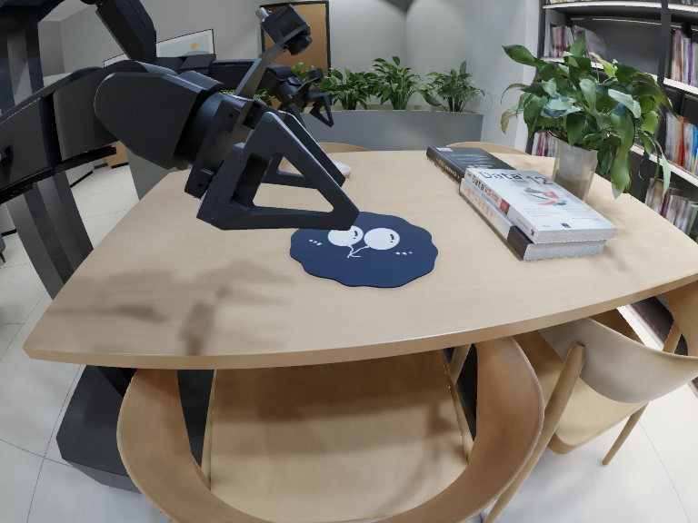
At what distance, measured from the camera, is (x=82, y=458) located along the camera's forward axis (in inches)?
20.95

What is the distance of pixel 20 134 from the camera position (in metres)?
0.14

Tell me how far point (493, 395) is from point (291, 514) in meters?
0.36

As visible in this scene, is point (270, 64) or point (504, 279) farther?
point (270, 64)

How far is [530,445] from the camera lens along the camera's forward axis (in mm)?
216

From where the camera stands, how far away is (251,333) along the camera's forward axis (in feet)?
1.05

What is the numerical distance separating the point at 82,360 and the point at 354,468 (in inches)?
17.62

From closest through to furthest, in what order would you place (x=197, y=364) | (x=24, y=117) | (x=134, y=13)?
(x=24, y=117) → (x=197, y=364) → (x=134, y=13)

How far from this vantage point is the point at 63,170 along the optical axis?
173 mm

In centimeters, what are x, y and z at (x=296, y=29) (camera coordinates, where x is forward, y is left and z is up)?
(16.5, 3.4, 15.1)

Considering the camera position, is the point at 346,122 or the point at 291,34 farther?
the point at 346,122

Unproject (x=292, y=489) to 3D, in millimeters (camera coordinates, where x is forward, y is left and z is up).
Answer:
(420, 94, -377)

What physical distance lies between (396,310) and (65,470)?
1.37m

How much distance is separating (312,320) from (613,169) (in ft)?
1.84

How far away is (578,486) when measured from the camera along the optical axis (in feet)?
2.14

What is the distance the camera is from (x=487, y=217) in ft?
1.70

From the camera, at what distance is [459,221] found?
1.709 feet
